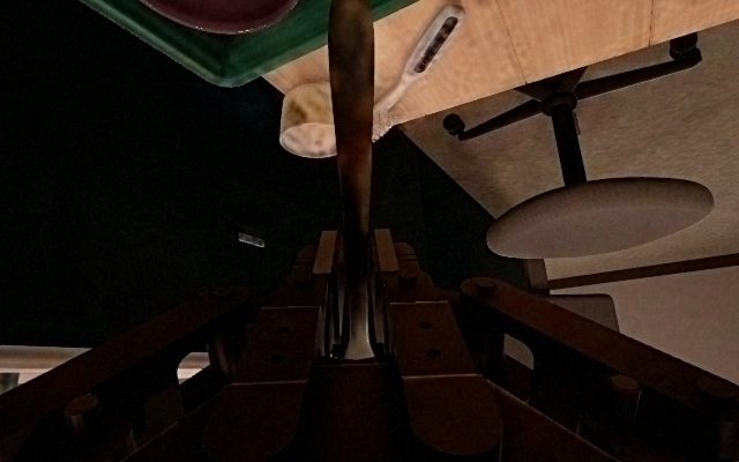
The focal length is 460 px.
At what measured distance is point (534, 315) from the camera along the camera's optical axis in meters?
0.10

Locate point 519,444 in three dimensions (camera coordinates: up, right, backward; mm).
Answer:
(-31, 22, -67)

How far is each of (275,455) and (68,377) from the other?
1.97 inches

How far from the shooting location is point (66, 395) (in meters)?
0.08

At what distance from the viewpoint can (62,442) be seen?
0.08 meters

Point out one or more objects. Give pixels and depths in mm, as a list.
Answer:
- thin utensil [355, 27]: 164 mm
- office chair [670, 209]: 963 mm

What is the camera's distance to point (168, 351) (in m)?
0.09

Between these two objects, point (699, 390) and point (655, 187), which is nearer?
point (699, 390)

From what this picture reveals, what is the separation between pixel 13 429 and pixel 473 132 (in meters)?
1.47

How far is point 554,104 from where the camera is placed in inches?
47.34

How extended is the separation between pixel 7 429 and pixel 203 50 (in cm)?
46.7

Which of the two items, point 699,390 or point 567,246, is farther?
point 567,246

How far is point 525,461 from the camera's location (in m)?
0.06

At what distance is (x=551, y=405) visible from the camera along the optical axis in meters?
0.09

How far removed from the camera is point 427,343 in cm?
8.1

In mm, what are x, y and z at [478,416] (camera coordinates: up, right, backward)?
(-24, 14, -61)

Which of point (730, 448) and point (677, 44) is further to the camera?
point (677, 44)

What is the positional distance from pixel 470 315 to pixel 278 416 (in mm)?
59
